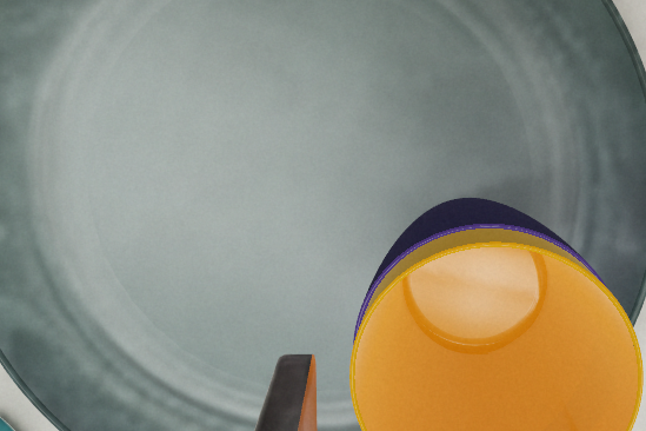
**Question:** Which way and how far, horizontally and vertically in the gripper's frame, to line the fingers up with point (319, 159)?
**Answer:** left: 5.6 centimetres and up: 1.5 centimetres

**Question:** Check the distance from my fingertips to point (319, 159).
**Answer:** ~15.3 centimetres

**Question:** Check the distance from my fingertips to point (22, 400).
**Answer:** ~25.3 centimetres

